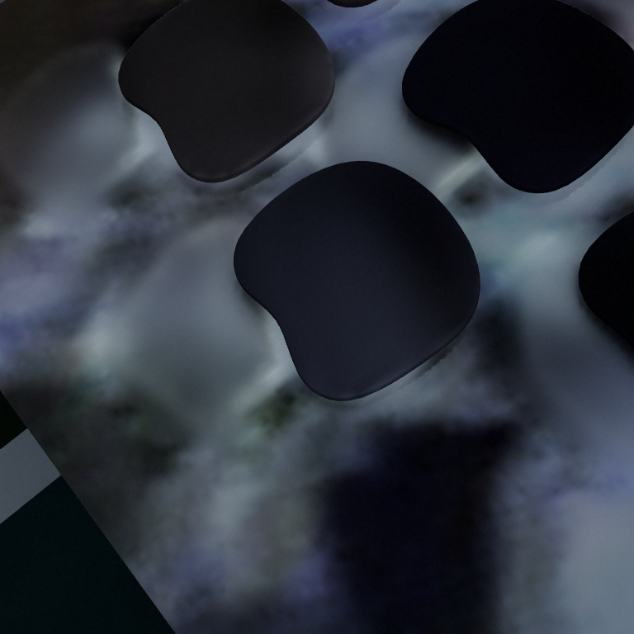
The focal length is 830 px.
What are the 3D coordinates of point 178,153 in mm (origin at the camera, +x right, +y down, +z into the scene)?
(-43, -51, 261)

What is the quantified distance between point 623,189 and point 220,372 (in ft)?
0.439

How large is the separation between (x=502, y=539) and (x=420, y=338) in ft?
0.187

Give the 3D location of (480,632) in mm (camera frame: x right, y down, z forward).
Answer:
(41, 80, 210)

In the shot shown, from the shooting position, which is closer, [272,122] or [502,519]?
[502,519]

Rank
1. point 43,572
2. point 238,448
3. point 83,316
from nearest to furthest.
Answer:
point 238,448 → point 83,316 → point 43,572

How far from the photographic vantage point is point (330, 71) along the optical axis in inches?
10.37

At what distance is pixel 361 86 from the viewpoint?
0.277 metres

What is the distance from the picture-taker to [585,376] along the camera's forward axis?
233 millimetres

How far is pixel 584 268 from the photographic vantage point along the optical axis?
0.785ft

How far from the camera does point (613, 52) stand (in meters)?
0.258

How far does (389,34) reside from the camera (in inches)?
11.16

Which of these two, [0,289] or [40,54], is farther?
[40,54]

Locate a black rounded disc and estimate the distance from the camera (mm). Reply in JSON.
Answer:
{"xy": [256, 61], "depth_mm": 264}

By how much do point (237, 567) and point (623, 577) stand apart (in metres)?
0.100

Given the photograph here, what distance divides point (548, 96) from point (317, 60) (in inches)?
2.86

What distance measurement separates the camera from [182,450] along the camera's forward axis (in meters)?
0.235

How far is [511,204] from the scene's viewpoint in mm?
255
